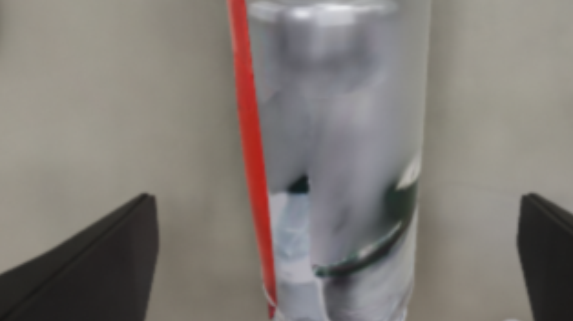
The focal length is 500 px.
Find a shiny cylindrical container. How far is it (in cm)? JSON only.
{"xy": [318, 41], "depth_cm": 10.3}
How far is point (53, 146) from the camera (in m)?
0.18
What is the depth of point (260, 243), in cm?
14.5
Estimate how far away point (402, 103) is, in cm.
12.0
